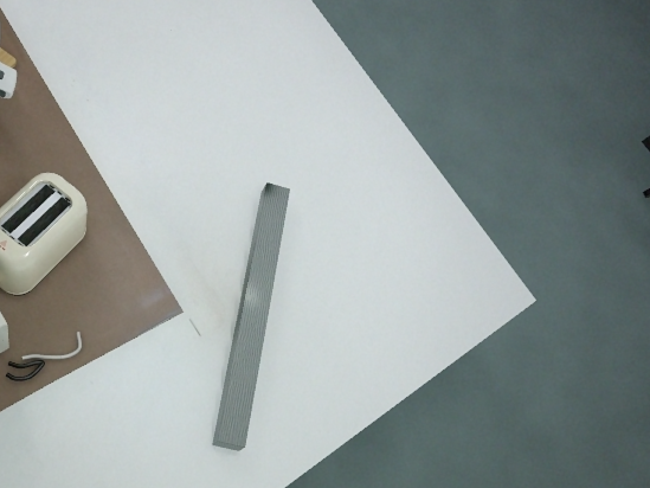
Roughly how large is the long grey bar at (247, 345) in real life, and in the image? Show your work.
Actual span ≈ 62.1 cm
Endpoints: (228, 448), (278, 186)
Apparent span = √((278 − 228)² + (448 − 186)²) = 267 px
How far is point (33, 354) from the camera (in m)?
1.593
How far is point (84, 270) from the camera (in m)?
1.704
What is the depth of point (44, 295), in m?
1.657
